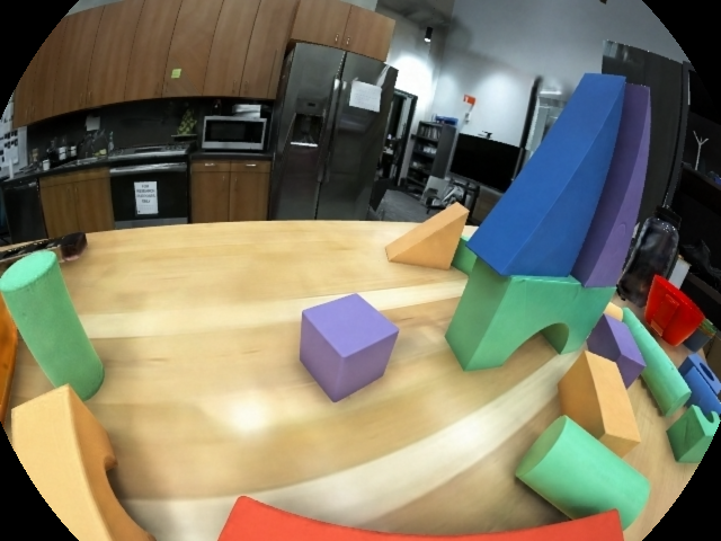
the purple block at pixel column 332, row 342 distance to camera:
11.9 centimetres
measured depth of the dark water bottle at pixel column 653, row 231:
28.9 centimetres
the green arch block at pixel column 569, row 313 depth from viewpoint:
15.9 centimetres
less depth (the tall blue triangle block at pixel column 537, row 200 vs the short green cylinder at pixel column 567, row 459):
the short green cylinder
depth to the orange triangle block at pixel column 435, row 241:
28.0 centimetres
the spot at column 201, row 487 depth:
7.2 centimetres
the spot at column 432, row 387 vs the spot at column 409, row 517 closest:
the spot at column 409, row 517
